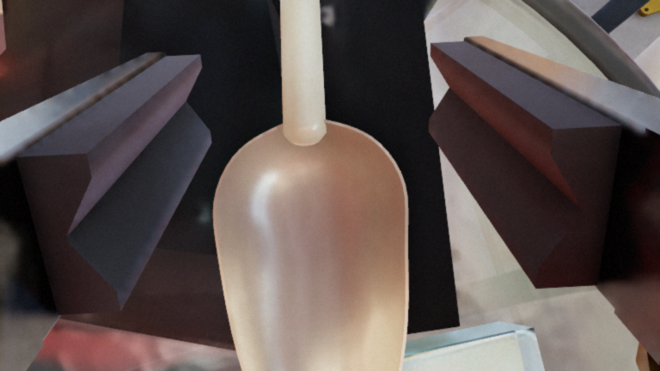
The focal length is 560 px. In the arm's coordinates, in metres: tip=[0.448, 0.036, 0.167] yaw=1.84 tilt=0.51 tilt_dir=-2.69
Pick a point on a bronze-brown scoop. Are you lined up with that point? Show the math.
Bronze-brown scoop: pixel (326, 304)
Spot straight below the gripper: (339, 145)
Error right in the picture ≈ -0.009 m
Error up in the picture ≈ -0.055 m
Picture right, in the arm's axes = (cos(yaw), sin(yaw)) = (cos(1.84), sin(1.84)) = (-0.266, 0.964)
Picture up, in the arm's axes = (-sin(yaw), cos(yaw)) = (-0.964, -0.266)
Move = error right × picture right + error up × picture up = -0.009 × (-0.266, 0.964) + (-0.055) × (-0.964, -0.266) = (0.055, 0.006) m
Goal = tip + move = (0.448, 0.036) + (0.055, 0.006) = (0.503, 0.042) m
Length of the move = √(0.055² + 0.006²) = 0.055 m
Lined up (within 0.02 m)? 0.055 ≥ 0.02, so no
